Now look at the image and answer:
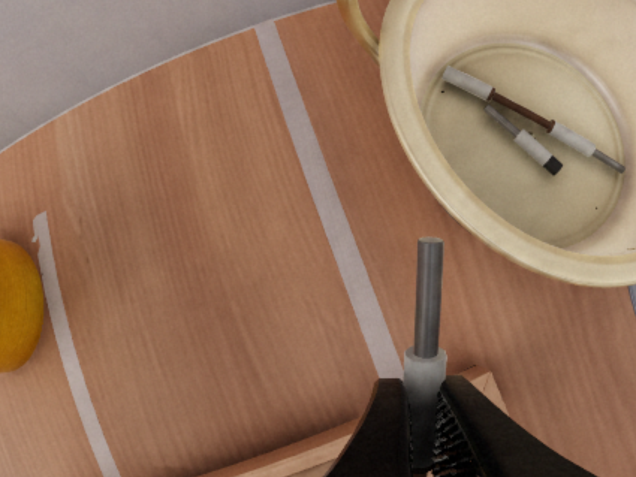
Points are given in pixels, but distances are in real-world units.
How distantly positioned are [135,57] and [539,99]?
0.23m

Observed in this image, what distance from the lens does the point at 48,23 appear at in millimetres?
168

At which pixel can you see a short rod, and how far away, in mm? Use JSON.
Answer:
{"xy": [555, 166], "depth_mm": 195}

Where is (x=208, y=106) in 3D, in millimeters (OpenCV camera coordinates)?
(-60, -71, 226)

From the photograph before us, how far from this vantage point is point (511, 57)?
0.706 ft

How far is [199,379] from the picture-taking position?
0.665 ft

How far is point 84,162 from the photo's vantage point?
22.9 cm

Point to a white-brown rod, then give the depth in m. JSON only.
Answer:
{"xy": [590, 148], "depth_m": 0.194}

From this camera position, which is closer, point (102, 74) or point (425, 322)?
point (425, 322)

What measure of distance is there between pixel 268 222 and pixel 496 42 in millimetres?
160

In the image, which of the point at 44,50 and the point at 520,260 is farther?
the point at 44,50

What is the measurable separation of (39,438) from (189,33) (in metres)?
0.25

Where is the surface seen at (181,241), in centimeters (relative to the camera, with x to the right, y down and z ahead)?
(-6.9, 0.1, 21.5)

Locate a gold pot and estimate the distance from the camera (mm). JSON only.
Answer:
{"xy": [579, 228], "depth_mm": 196}

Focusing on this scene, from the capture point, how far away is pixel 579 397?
18.3 centimetres

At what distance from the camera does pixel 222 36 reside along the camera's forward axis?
0.769 feet

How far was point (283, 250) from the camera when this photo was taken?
209 millimetres

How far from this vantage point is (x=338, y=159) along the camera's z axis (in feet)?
0.70

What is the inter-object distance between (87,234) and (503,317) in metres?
0.22

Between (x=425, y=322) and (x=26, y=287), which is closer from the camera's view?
(x=425, y=322)
